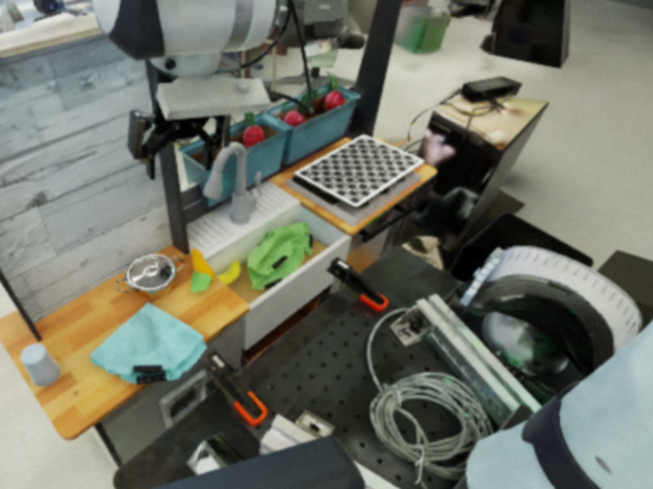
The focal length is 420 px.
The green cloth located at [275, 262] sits 100.2 cm from the camera.
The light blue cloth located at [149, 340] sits 69.8 cm from the camera.
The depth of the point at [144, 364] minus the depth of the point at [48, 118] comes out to 11.0 cm.
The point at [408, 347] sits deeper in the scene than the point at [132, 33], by 28.6 cm.
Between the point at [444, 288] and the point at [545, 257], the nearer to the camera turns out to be the point at [545, 257].
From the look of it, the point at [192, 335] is 72.2 cm from the camera.
